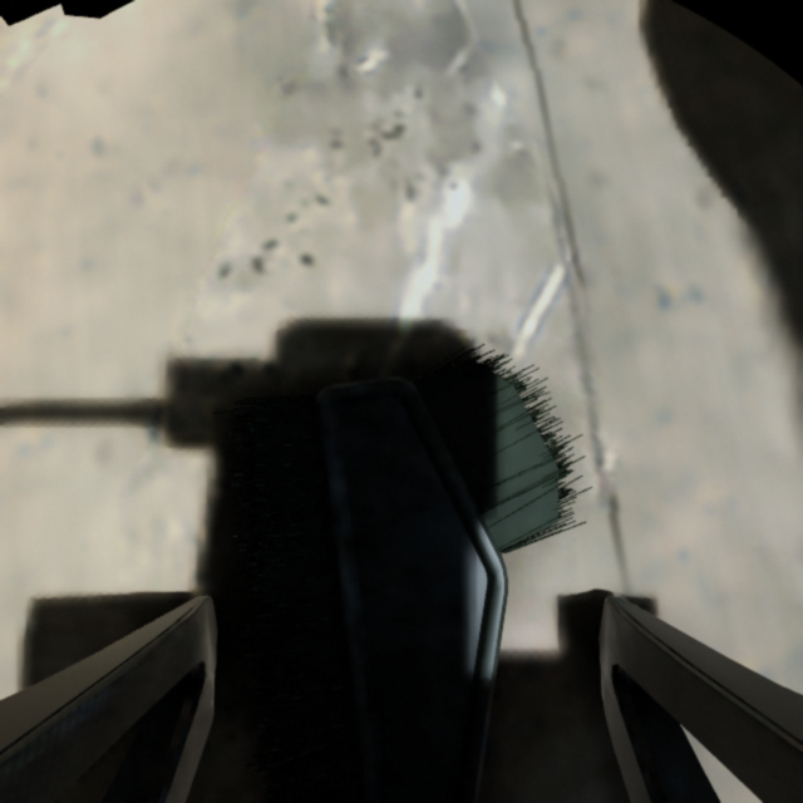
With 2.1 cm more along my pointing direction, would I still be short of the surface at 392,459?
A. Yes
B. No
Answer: B.
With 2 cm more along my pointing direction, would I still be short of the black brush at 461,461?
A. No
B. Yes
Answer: A.
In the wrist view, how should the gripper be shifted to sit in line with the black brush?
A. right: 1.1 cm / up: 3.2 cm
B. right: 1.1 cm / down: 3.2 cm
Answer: A.
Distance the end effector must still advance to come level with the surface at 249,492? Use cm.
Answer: 0.5 cm
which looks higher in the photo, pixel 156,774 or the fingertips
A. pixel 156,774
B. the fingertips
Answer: B.
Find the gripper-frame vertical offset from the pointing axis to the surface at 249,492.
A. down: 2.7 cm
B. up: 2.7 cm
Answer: B.
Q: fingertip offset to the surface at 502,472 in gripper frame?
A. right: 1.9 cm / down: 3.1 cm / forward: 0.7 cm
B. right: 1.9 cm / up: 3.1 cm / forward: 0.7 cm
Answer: B.
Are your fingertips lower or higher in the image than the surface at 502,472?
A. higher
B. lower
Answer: B.
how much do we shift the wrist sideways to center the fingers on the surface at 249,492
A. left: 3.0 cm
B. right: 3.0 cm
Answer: A.
